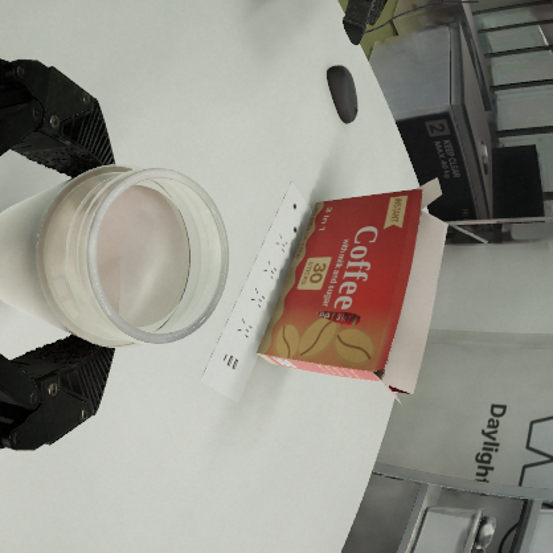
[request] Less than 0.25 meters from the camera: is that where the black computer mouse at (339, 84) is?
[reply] No.
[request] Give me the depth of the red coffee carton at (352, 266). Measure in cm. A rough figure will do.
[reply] About 46 centimeters.
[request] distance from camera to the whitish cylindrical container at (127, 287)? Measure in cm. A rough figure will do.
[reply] About 14 centimeters.
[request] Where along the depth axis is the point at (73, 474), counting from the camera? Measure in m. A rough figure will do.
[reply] About 0.28 meters.
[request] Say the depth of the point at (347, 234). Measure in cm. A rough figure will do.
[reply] About 49 centimeters.
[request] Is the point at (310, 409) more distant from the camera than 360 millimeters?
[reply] Yes.
